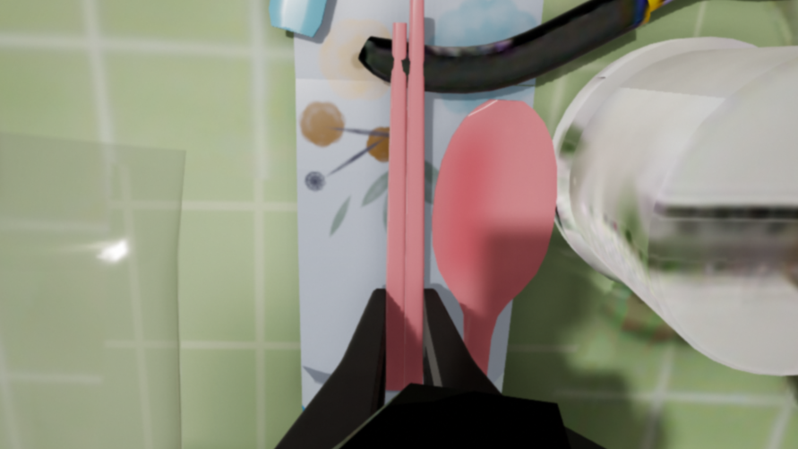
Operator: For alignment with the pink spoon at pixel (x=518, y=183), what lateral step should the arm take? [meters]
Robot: That's 0.030 meters to the right.
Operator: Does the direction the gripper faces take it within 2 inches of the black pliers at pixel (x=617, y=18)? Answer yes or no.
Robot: No
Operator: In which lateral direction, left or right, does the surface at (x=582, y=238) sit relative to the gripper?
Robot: Confirmed: right.
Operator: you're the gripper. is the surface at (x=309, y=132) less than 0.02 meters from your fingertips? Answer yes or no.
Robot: No
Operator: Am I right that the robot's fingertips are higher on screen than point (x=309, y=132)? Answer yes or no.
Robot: No.
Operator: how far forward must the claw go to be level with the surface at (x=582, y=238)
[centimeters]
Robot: That'd be 0.7 centimeters.
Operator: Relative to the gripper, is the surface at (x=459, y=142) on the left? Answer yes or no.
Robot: No
